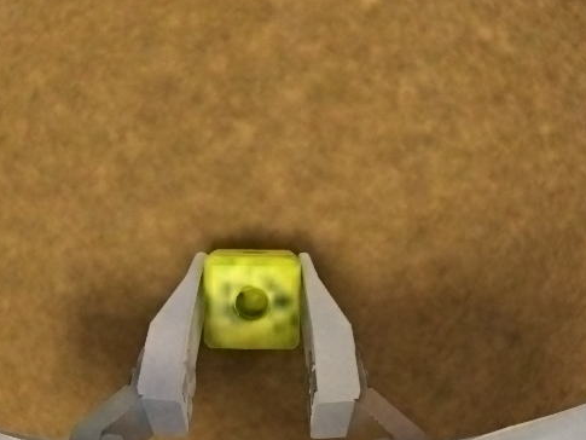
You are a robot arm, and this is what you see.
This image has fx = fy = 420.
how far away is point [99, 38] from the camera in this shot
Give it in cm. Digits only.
18
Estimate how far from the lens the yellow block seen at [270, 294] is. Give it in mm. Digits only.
147
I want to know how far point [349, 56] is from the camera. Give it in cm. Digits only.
18
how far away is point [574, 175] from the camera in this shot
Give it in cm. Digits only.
19
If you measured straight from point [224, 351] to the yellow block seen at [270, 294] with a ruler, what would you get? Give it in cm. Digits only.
5
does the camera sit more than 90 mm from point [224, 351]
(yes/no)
yes
